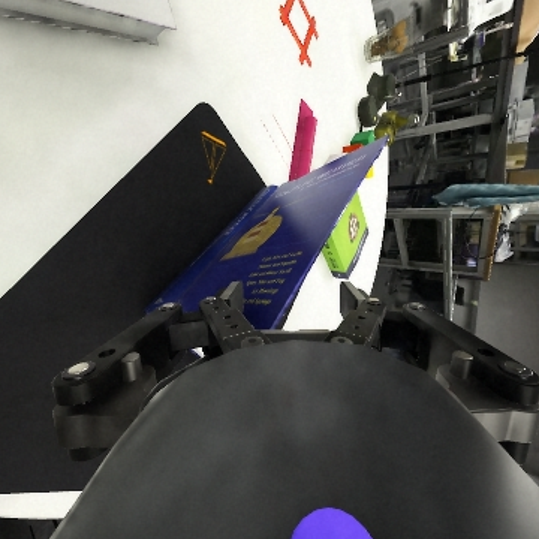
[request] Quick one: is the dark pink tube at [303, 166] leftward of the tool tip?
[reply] No
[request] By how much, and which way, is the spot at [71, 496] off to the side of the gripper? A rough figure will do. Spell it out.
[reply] Left by twenty-two centimetres
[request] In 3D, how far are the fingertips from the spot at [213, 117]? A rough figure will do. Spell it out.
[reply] Twenty-nine centimetres
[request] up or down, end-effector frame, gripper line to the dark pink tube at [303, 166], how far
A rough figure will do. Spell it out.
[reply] Up by thirteen centimetres
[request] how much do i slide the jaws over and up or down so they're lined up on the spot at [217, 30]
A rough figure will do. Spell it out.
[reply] Left by ten centimetres; up by twenty-nine centimetres
